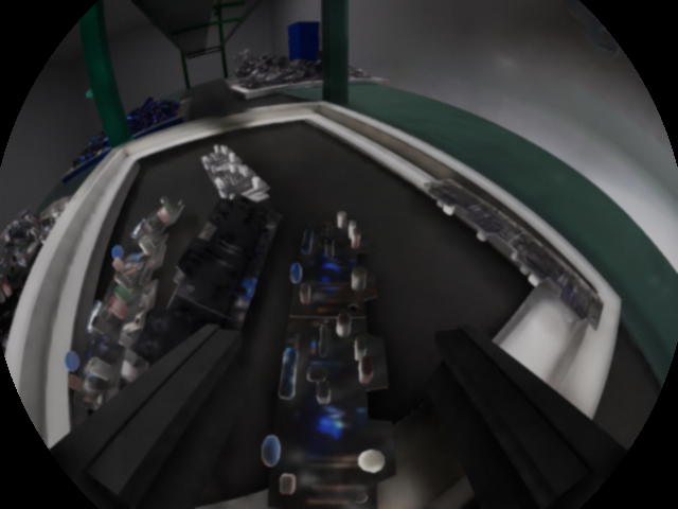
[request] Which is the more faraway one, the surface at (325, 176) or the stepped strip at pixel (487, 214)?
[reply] The surface at (325, 176).
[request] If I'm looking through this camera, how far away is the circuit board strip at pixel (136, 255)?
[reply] 115 millimeters.
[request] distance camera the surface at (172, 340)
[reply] 75 millimeters.
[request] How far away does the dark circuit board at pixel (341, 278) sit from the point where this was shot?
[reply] 119 millimeters.
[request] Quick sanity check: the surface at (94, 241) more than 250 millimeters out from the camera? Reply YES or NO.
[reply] NO.
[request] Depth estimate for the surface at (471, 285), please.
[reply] 125 millimeters.
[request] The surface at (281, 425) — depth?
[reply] 65 millimeters.
